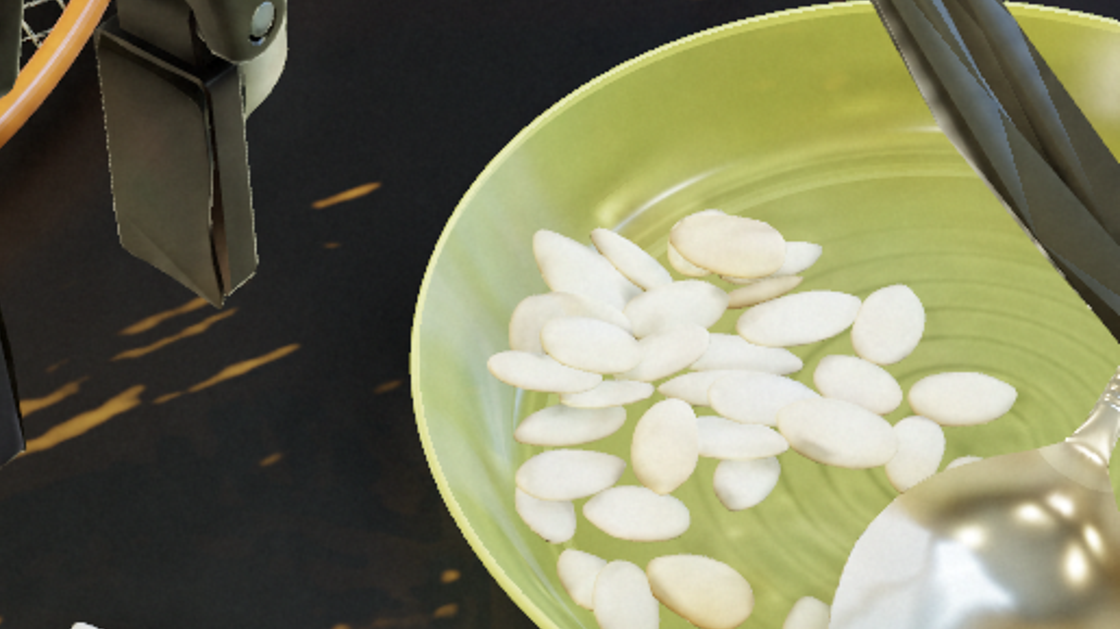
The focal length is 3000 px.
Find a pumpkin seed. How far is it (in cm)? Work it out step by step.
Pixel: (729, 475)
Opposite edges: (713, 486), (776, 483)
Span in pixels = √((776 - 713)² + (486 - 483)²) = 63 px
Real span ≈ 1.0 cm
Depth = focal length × real span / span in pixels = 3000 × 1.0 / 63 = 47.6 cm
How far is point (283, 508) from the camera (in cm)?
49.7
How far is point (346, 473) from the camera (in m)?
0.502
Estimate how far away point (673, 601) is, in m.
0.475
